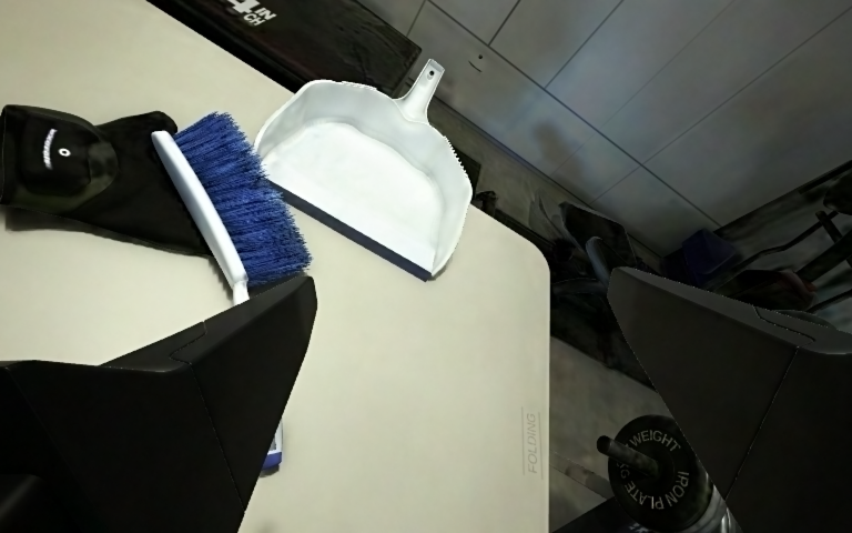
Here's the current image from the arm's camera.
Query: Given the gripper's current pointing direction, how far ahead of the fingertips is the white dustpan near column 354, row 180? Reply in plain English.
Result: 14.8 inches forward.
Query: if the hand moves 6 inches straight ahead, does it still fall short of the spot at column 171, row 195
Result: Yes
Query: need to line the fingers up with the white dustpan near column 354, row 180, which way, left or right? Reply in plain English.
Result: Easy: left.
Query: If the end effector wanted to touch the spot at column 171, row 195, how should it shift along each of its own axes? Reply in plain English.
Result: Measured from the fingertips in the gripper's frame, the spot at column 171, row 195 lies 9.2 inches to the left, 1.3 inches down and 9.2 inches forward.
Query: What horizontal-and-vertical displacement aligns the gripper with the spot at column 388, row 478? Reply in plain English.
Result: You'd go 1.7 inches to the left and 9.8 inches down.
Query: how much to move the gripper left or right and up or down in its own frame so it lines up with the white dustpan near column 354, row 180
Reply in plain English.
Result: The sideways and vertical offset from the gripper's axis to the white dustpan near column 354, row 180 is 3.9 inches to the left and 2.0 inches down.
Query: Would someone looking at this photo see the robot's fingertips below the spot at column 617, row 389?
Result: No.
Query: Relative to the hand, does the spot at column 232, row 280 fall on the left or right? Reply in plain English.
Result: It's left for the spot at column 232, row 280.
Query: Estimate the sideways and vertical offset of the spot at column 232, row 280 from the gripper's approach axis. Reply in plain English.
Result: Aligning the claw with the spot at column 232, row 280 in the end effector's frame takes 6.6 inches to the left and 3.5 inches down.
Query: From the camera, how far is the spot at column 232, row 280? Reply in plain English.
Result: The camera is 12.3 inches from the spot at column 232, row 280.
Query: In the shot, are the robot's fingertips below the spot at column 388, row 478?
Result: No.
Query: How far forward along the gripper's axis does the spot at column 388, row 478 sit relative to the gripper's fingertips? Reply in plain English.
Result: Roughly 4.7 inches ahead of the tips.
